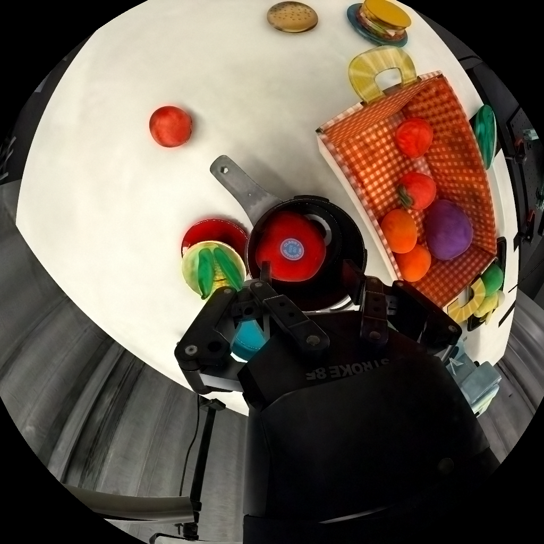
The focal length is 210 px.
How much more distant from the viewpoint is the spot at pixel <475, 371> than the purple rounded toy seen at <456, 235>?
5.1cm, approximately.

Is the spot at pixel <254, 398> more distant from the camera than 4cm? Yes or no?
yes

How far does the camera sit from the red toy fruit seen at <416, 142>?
Somewhere near 15.9cm.

